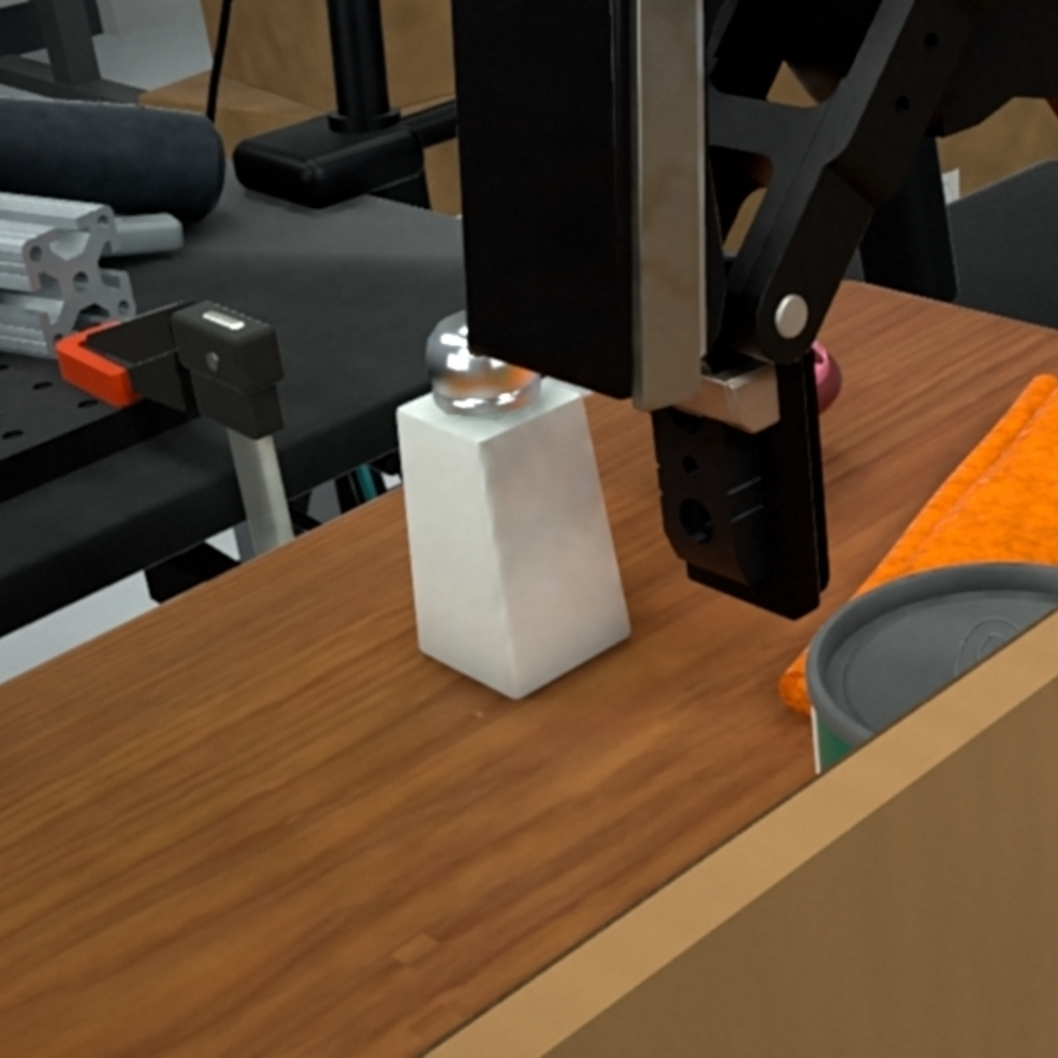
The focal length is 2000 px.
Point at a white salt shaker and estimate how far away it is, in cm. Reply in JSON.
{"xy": [531, 561], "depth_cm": 42.7}
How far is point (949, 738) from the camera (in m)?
0.11
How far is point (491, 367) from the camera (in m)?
0.41
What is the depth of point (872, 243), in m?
1.11
